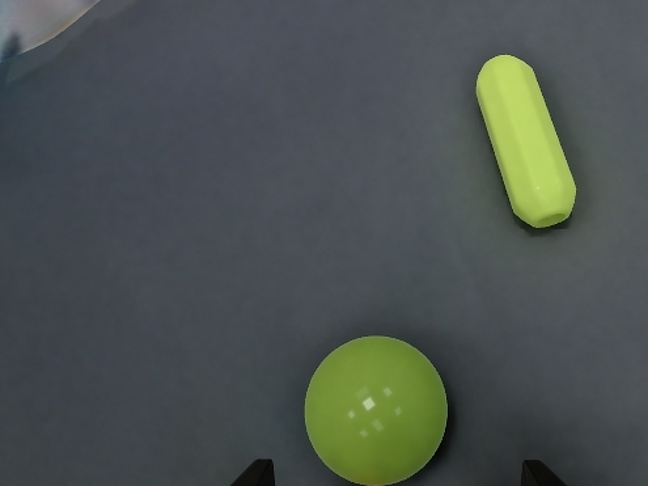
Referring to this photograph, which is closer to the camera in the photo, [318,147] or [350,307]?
[350,307]

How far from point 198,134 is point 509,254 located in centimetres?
11.2

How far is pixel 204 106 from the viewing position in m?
0.21

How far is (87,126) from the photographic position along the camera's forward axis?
8.59 inches

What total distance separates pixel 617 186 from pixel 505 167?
0.121ft

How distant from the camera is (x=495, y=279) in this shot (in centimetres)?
16.9

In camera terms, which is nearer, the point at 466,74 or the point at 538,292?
the point at 538,292

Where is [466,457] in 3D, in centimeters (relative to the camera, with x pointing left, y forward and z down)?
(-3.8, 15.6, 5.7)

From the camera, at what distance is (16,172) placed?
0.22 metres

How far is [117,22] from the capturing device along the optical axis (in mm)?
232

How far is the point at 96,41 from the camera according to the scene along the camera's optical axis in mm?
231

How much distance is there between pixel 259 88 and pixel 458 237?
0.09 m

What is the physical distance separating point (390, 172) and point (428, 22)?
60 millimetres

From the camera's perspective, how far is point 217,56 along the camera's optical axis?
0.22 meters

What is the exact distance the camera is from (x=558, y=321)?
162 millimetres

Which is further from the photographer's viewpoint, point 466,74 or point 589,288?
point 466,74

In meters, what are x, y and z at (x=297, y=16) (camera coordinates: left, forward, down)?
(0.009, 0.216, -0.083)
